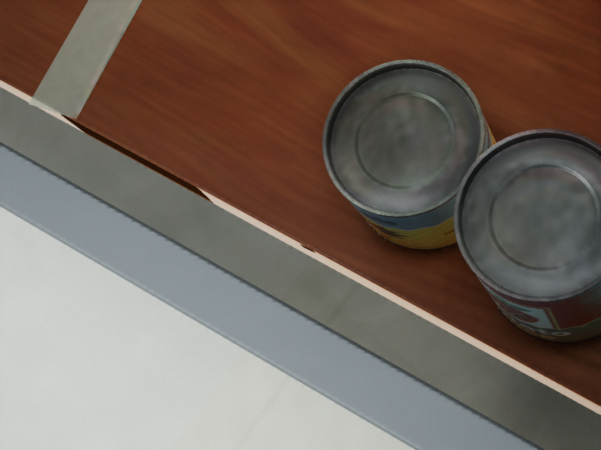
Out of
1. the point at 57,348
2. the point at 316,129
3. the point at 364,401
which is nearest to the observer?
the point at 316,129

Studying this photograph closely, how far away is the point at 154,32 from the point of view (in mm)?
688

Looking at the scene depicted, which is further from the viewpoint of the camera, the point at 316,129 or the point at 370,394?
the point at 370,394

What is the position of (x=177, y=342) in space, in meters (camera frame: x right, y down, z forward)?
(-0.122, 0.117, 1.448)

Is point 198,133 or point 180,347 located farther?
point 180,347

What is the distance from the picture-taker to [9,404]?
1.48m

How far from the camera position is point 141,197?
4.922 feet

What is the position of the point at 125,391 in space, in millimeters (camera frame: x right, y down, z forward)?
(-174, 166, 1450)

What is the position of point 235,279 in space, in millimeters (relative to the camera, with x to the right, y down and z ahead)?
(-60, 50, 1351)

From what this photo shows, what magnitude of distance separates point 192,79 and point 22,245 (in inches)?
34.85

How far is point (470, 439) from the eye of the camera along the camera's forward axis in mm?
1255

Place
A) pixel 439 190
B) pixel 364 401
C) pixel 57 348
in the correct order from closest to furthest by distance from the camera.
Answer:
1. pixel 439 190
2. pixel 364 401
3. pixel 57 348

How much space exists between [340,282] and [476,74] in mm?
790

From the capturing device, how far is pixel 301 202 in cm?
64.5

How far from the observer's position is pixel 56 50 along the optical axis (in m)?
0.70

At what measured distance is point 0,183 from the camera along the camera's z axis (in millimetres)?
1445

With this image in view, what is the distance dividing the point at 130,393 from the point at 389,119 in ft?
2.98

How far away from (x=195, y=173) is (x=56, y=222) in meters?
0.78

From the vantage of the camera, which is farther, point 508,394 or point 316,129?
point 508,394

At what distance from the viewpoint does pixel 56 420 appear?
146.1 cm

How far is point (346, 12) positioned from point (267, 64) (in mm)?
43

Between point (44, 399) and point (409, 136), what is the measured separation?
37.82 inches

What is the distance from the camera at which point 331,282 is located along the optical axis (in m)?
1.42
